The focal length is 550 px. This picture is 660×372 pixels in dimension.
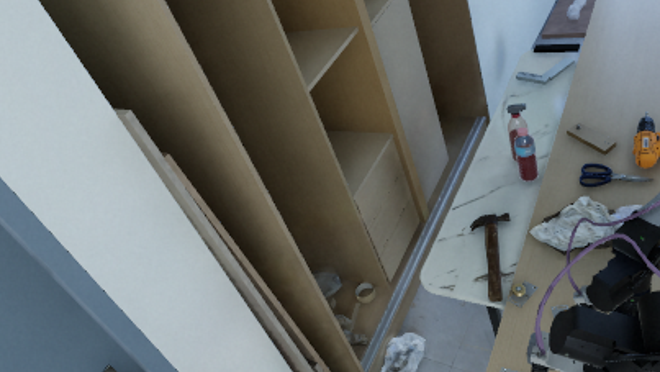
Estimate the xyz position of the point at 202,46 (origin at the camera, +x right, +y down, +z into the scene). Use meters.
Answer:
(-0.423, -0.461, 1.789)

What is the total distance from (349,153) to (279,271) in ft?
2.176

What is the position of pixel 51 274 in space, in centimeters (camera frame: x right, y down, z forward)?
(-53.8, 17.0, 105.0)

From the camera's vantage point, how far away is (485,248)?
150.2 cm

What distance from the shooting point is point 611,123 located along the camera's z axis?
1693mm

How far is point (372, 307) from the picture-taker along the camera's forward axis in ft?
7.522

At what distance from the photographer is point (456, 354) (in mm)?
2143

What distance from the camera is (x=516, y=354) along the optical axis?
4.110ft

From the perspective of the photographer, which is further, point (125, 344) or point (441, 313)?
point (441, 313)

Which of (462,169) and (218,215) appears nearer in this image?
(218,215)

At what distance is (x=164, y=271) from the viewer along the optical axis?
1.239 meters

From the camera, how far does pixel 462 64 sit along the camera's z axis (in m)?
2.805

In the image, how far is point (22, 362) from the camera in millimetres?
1035

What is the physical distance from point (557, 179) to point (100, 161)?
122.8cm

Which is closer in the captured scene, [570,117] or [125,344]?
[125,344]

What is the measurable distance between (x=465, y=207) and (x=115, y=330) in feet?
3.366

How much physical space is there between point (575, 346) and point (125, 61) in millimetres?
1158
